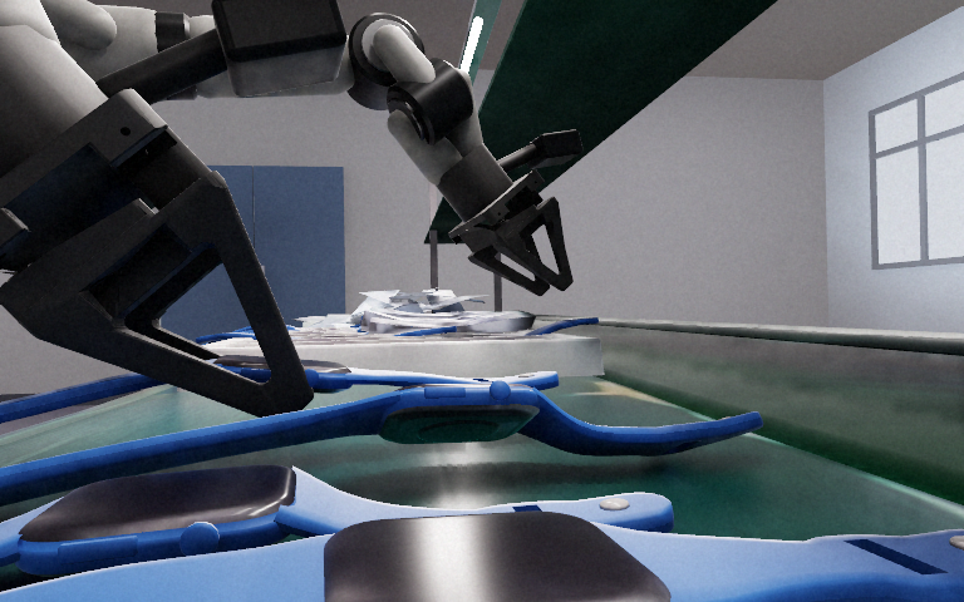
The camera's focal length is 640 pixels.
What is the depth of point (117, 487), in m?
0.135
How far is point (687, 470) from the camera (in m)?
0.206
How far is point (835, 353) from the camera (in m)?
0.682
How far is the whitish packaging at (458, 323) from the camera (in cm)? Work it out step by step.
True size ≈ 16.8 cm
Endpoints: (369, 328), (534, 319)
Size in pixels = √((534 − 369)² + (328 − 319)²) = 165 px
Distance from the camera = focal length × true size ÷ size in pixels = 640 × 16.8 ÷ 165 = 65.2 cm
